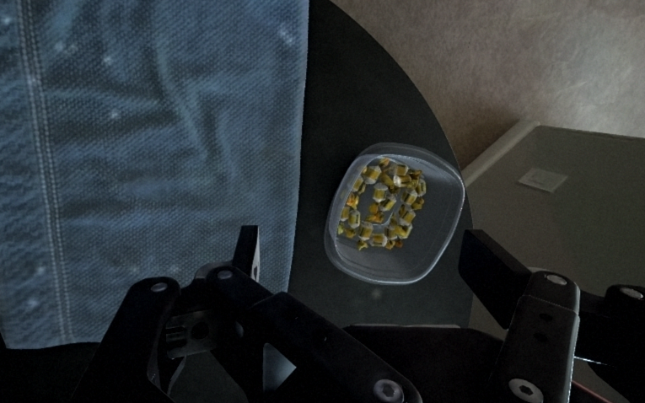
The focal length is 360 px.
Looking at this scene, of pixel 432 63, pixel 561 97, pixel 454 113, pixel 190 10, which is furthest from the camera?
pixel 561 97

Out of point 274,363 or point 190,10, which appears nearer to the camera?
point 274,363

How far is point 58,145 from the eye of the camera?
0.341m

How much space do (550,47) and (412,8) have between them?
63.2 centimetres

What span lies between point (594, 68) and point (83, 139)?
74.52 inches

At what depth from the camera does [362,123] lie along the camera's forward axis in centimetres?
46.3

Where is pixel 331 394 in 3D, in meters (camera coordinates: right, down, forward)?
(0.001, 0.036, 0.071)

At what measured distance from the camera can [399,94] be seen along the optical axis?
1.538 feet

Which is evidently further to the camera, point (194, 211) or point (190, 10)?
point (194, 211)

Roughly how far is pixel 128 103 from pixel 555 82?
1669 millimetres

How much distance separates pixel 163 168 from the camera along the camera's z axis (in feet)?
1.266

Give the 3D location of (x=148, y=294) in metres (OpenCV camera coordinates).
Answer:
(-0.048, 0.025, 0.095)

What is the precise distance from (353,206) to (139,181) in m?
0.262

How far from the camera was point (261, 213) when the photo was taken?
44.8cm

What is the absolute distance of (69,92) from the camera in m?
0.329

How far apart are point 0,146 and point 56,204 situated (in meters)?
0.076

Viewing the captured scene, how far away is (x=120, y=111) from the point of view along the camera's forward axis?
1.154 ft

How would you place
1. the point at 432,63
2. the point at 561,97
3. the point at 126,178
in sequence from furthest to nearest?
1. the point at 561,97
2. the point at 432,63
3. the point at 126,178

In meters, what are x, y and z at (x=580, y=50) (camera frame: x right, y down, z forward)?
(1.018, -0.609, 1.520)

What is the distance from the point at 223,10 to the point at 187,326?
35.5cm

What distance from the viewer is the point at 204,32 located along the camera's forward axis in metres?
0.358

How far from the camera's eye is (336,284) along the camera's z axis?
0.530 meters

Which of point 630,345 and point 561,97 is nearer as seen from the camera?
point 630,345
